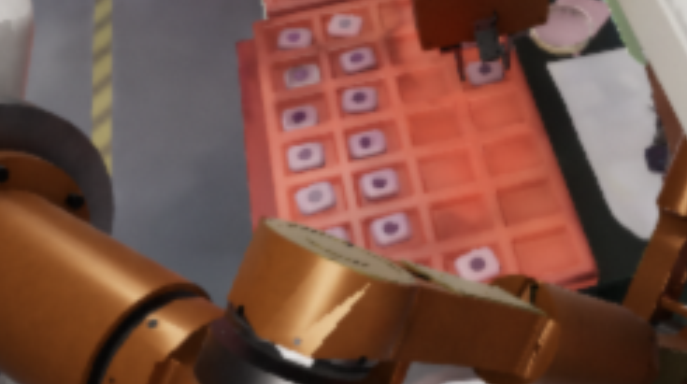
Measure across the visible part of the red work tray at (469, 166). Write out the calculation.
Physical span ≈ 33.2 cm
Edges: (275, 185), (543, 128)
Span in pixels = sqrt((543 - 275)^2 + (185 - 128)^2) = 274 px
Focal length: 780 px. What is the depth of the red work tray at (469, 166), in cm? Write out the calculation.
Depth = focal length * physical span / span in pixels = 780 * 33.2 / 274 = 94.5 cm
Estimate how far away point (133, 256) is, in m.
0.371
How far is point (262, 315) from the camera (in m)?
0.305
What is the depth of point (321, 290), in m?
0.303
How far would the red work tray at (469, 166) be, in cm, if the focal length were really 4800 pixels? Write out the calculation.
Depth = focal length * physical span / span in pixels = 4800 * 33.2 / 274 = 581.6 cm
